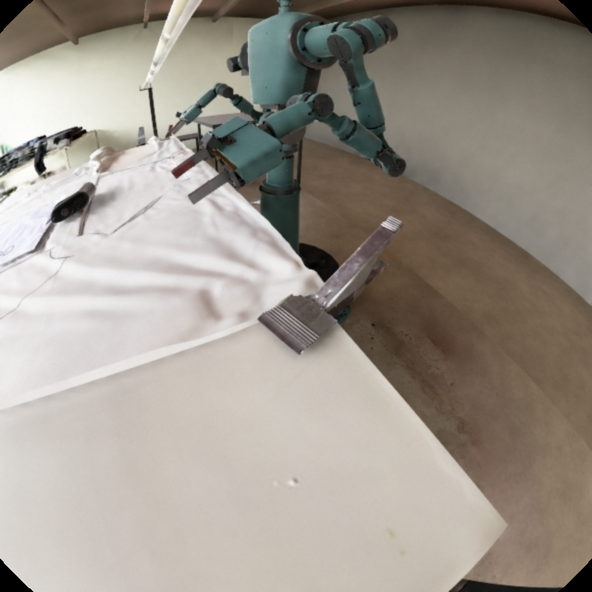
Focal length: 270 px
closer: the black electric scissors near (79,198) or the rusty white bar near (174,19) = rusty white bar
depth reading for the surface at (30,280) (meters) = 0.323
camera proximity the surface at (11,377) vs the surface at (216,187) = surface at (11,377)
